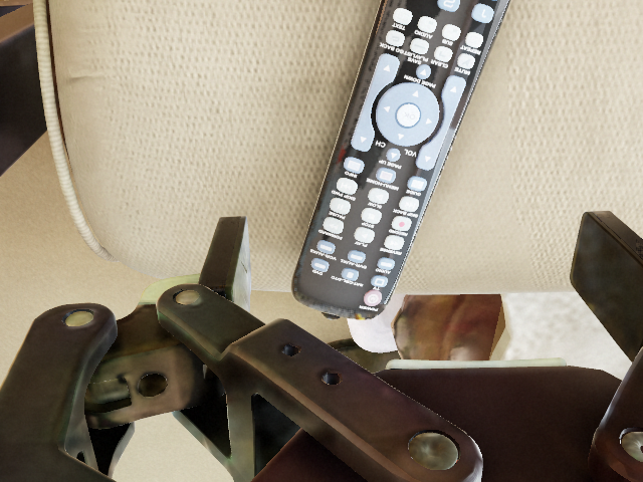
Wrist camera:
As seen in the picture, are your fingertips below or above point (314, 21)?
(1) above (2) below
(2) below
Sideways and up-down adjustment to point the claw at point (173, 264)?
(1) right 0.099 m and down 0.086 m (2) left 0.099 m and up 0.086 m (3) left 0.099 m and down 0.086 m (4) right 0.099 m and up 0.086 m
(3) left 0.099 m and down 0.086 m
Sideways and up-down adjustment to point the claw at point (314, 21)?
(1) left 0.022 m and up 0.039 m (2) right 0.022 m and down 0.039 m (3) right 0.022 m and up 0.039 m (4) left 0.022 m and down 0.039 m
(1) left 0.022 m and up 0.039 m
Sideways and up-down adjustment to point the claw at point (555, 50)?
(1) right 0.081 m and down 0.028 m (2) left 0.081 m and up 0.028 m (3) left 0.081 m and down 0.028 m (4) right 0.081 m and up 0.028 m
(4) right 0.081 m and up 0.028 m
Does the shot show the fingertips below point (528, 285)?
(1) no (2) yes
(1) no
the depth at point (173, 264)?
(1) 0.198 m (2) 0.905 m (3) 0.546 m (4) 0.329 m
(4) 0.329 m
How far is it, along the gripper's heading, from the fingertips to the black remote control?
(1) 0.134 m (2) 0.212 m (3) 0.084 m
(3) 0.084 m
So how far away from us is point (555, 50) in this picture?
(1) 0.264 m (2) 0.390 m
(1) 0.264 m
